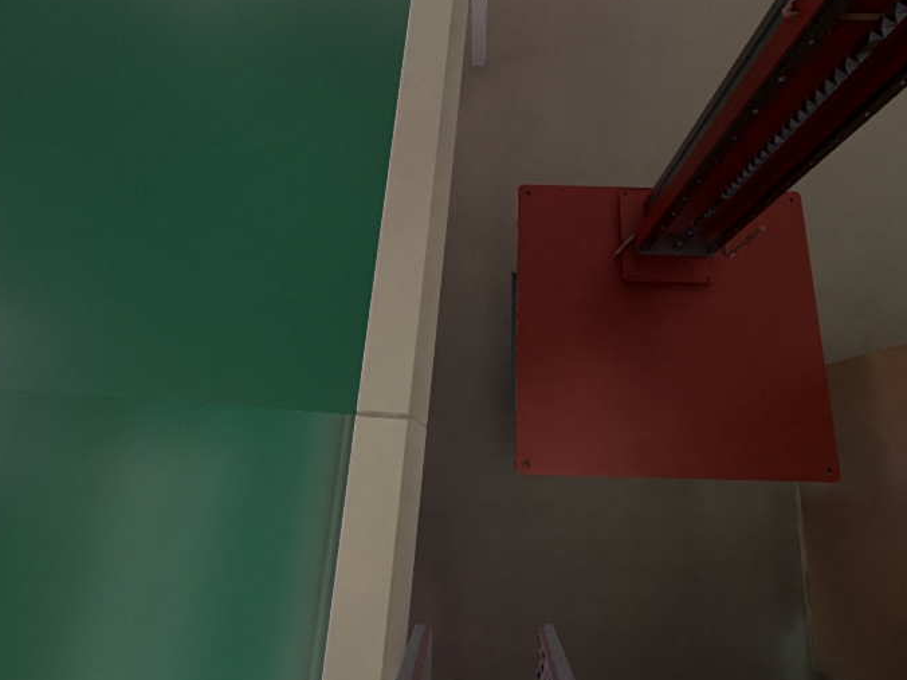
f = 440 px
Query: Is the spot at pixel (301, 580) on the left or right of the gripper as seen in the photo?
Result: Should be left.
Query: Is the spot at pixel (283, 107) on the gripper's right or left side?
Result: The spot at pixel (283, 107)? left.
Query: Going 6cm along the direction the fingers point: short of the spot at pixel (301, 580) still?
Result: Yes
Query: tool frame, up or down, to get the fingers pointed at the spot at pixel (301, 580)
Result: The gripper should go down.
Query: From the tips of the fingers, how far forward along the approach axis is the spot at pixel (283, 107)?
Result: Around 6.2in to go.
